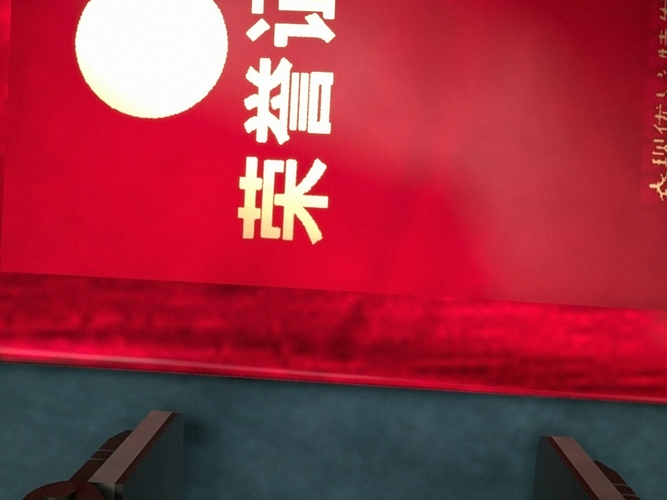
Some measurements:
[INFO] camera depth of the point at <309, 258>: 14.1 centimeters.
[INFO] sensor-to-point at <281, 111> distance: 14.0 centimeters.
[INFO] real distance the point at <113, 380> to the point at <659, 337>: 13.6 centimeters.
[INFO] distance between the point at <309, 258> and the point at <403, 408>: 4.7 centimeters.
[INFO] depth at the point at <387, 120>: 14.0 centimeters.
